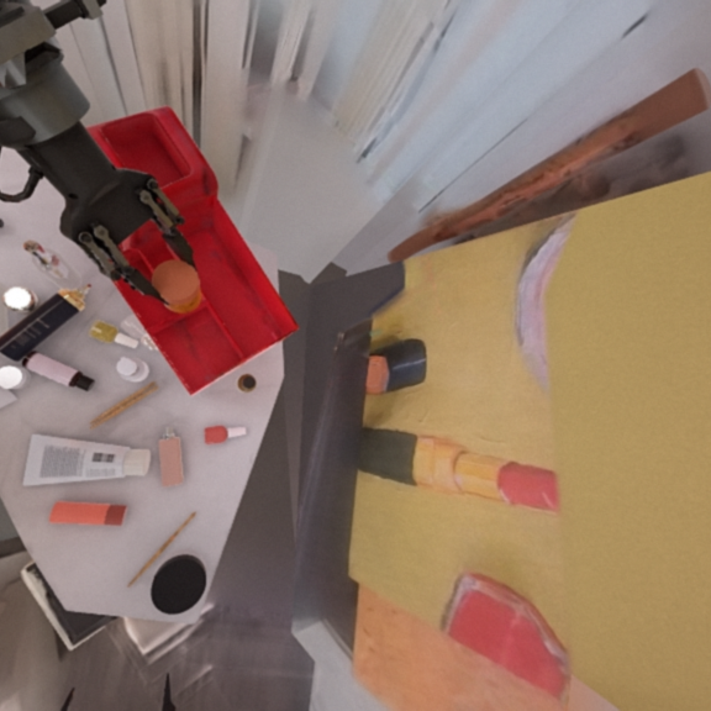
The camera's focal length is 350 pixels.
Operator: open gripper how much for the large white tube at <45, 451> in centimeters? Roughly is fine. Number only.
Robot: 6
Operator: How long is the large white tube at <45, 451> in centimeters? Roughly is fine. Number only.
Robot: 15
